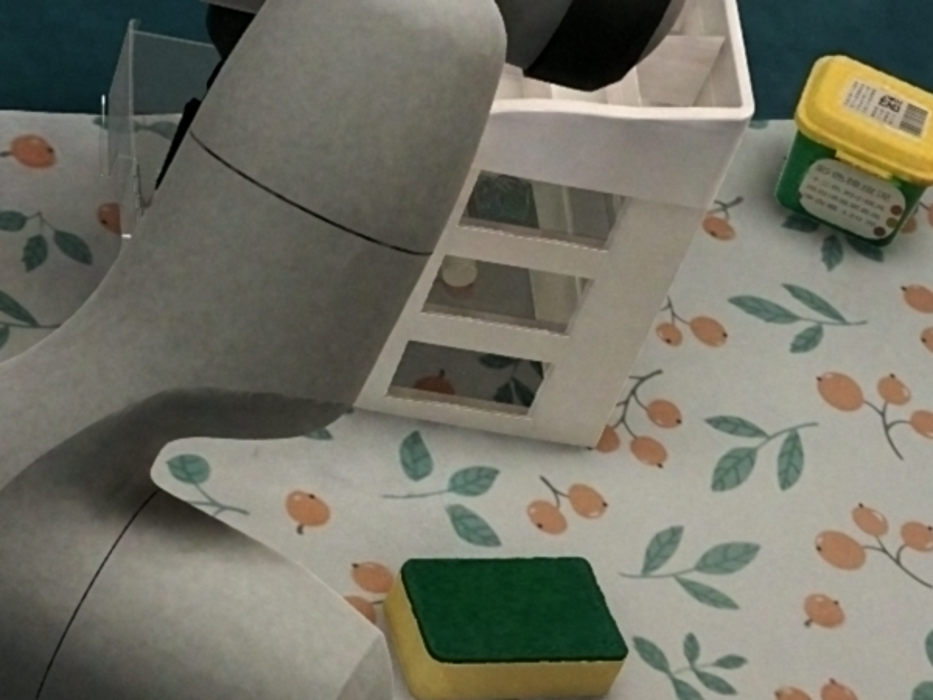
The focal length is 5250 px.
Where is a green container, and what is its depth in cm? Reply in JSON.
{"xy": [824, 196], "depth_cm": 298.2}
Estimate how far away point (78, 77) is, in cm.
289.2
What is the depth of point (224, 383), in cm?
207.9
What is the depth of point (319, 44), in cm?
205.9
